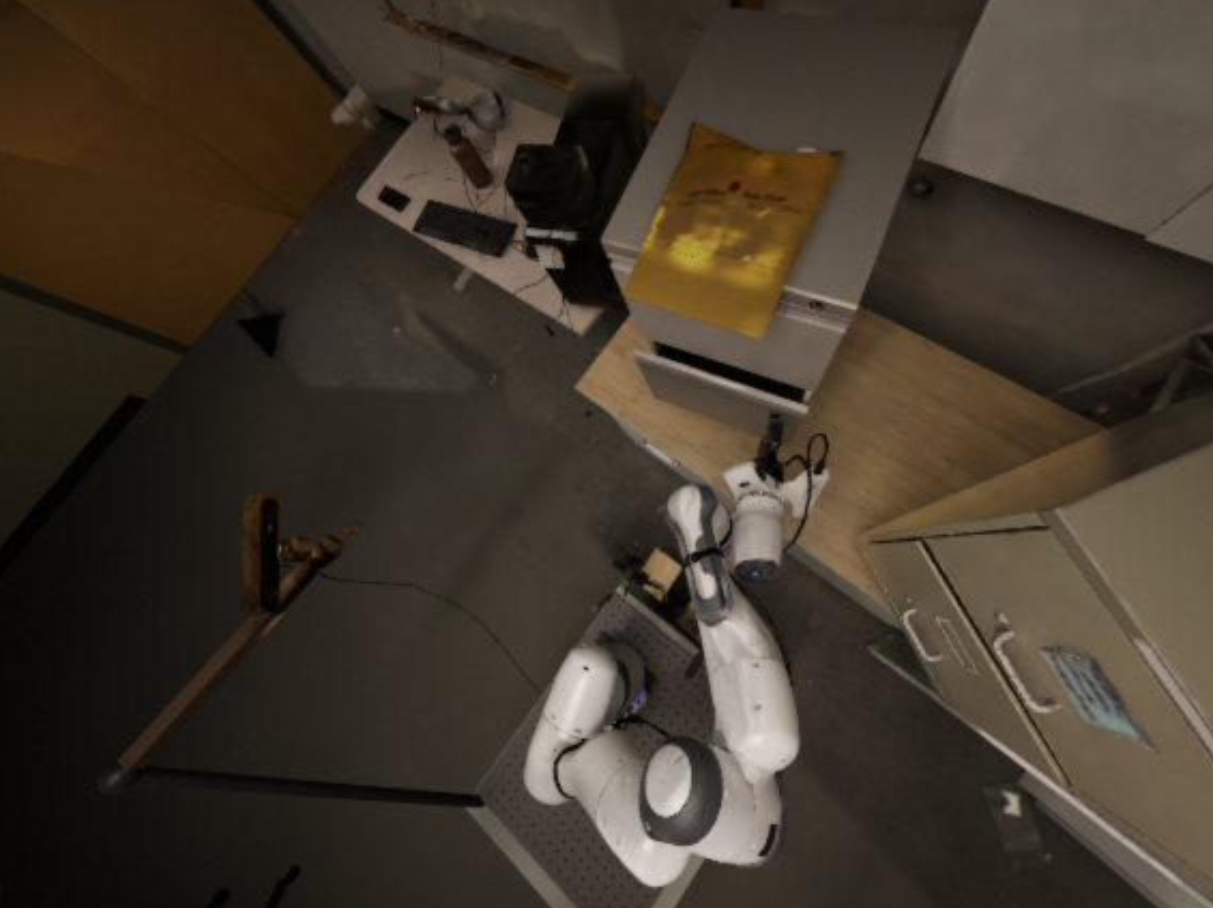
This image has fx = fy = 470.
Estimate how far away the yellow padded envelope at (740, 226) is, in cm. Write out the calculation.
Real size ≈ 21.6 cm
Edges: (663, 195), (800, 251)
Size in pixels = √((800 - 663)² + (251 - 195)²) = 148 px
Distance from the camera = focal length · real size / size in pixels = 470 · 21.6 / 148 = 68.6 cm
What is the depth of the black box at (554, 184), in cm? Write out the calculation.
Real size ≈ 23.9 cm
Edges: (504, 180), (596, 188)
Size in pixels = √((596 - 504)² + (188 - 180)²) = 92 px
Distance from the camera = focal length · real size / size in pixels = 470 · 23.9 / 92 = 122.1 cm
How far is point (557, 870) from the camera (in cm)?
107.3
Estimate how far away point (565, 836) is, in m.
1.09
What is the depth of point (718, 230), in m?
0.66
